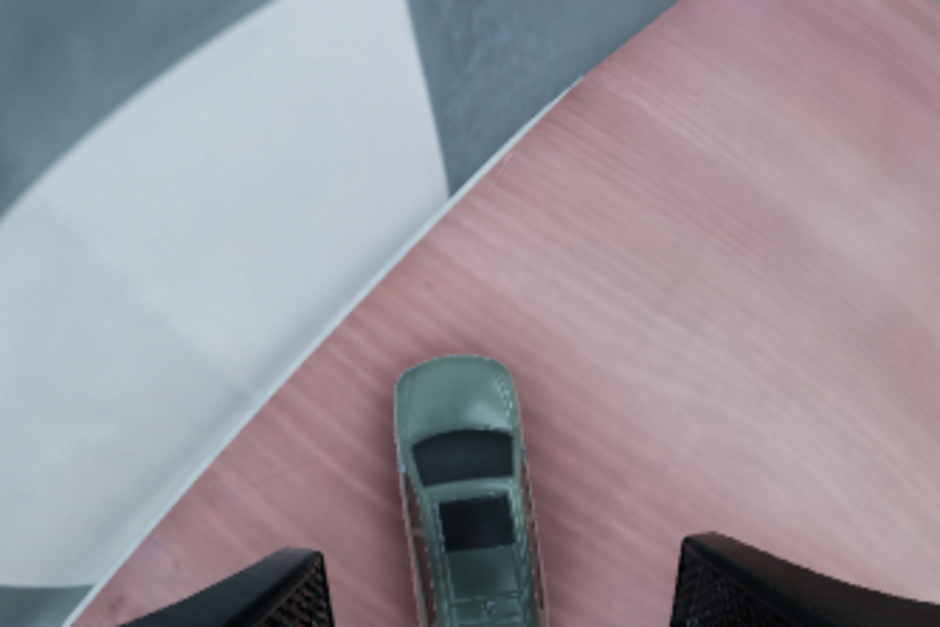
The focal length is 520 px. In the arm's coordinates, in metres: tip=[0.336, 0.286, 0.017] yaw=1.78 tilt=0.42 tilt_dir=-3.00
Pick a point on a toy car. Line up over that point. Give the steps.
Toy car: pixel (482, 501)
Where the gripper would land: (495, 600)
Gap right in the image ≈ -0.002 m
Gap up in the image ≈ 0.019 m
Image right, in the arm's axes = (cos(yaw), sin(yaw)) = (cos(1.78), sin(1.78)) = (-0.208, 0.978)
Image up, in the arm's axes = (-sin(yaw), cos(yaw)) = (-0.978, -0.208)
Move = gap right · image right + gap up · image up = -0.002 · (-0.208, 0.978) + 0.019 · (-0.978, -0.208) = (-0.018, -0.006) m
New position = tip + move = (0.336, 0.286) + (-0.018, -0.006) = (0.318, 0.280) m
Distance to move = √((-0.018)² + (-0.006)²) = 0.019 m
Lined up before the move (within 0.02 m)? 0.019 < 0.02, so yes
